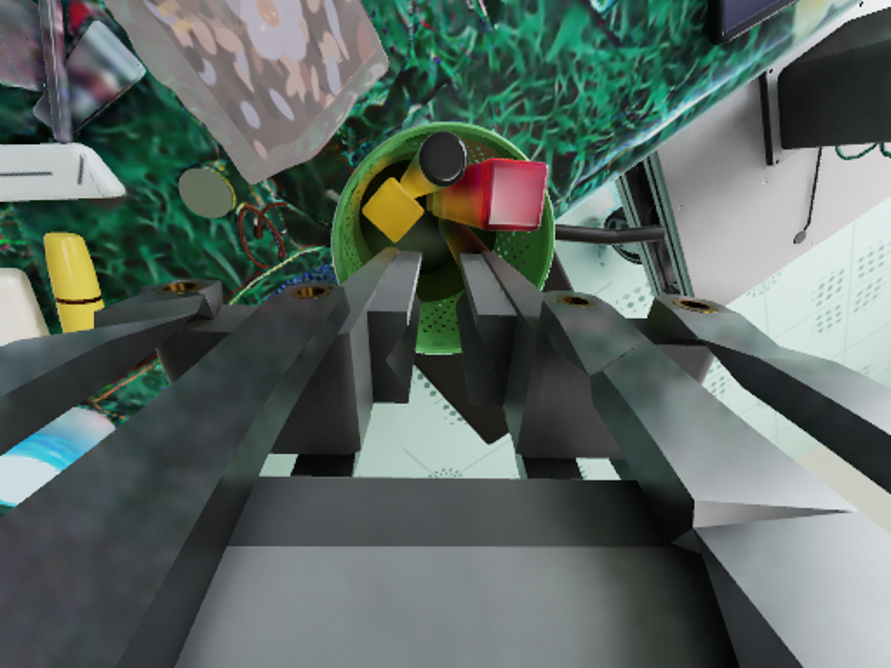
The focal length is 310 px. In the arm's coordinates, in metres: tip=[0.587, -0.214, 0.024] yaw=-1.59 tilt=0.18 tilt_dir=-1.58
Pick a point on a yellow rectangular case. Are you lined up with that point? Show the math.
Yellow rectangular case: at (399, 207)
Going straight down, the gripper lands at: (407, 234)
Offset right in the image ≈ -0.011 m
Offset up in the image ≈ 0.022 m
Image right, in the arm's axes = (cos(yaw), sin(yaw)) = (cos(-1.59), sin(-1.59)) = (-0.019, -1.000)
Image up, in the arm's axes = (-sin(yaw), cos(yaw)) = (1.000, -0.019)
Move = offset right × image right + offset up × image up = -0.011 × (-0.019, -1.000) + 0.022 × (1.000, -0.019) = (0.022, 0.011) m
Target = tip + move = (0.587, -0.214) + (0.022, 0.011) = (0.609, -0.203) m
Length of the move = √(0.022² + 0.011²) = 0.025 m
Lined up (within 0.02 m)? 0.025 ≥ 0.02, so no
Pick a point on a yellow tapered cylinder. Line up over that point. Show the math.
Yellow tapered cylinder: at (70, 253)
Going straight down, the gripper lands at: (407, 234)
Offset right in the image ≈ -0.181 m
Offset up in the image ≈ -0.011 m
Image right, in the arm's axes = (cos(yaw), sin(yaw)) = (cos(-1.59), sin(-1.59)) = (-0.019, -1.000)
Image up, in the arm's axes = (-sin(yaw), cos(yaw)) = (1.000, -0.019)
Move = offset right × image right + offset up × image up = -0.181 × (-0.019, -1.000) + (-0.011) × (1.000, -0.019) = (-0.008, 0.181) m
Target = tip + move = (0.587, -0.214) + (-0.008, 0.181) = (0.579, -0.033) m
Length of the move = √((-0.008)² + 0.181²) = 0.181 m
Lined up already (within 0.02 m)? 0.181 ≥ 0.02, so no
